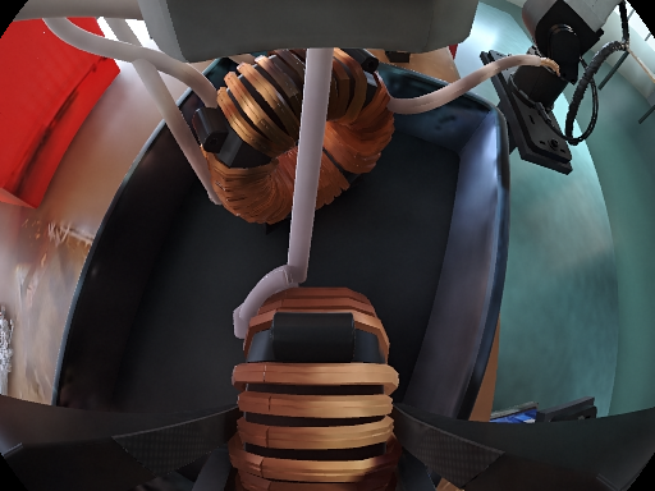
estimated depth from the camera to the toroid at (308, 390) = 5.9 cm
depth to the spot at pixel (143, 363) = 15.9 cm
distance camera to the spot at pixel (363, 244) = 18.8 cm
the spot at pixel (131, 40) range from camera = 6.3 cm
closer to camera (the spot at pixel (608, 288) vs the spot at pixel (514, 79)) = the spot at pixel (514, 79)
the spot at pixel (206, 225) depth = 19.4 cm
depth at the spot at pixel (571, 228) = 100.6 cm
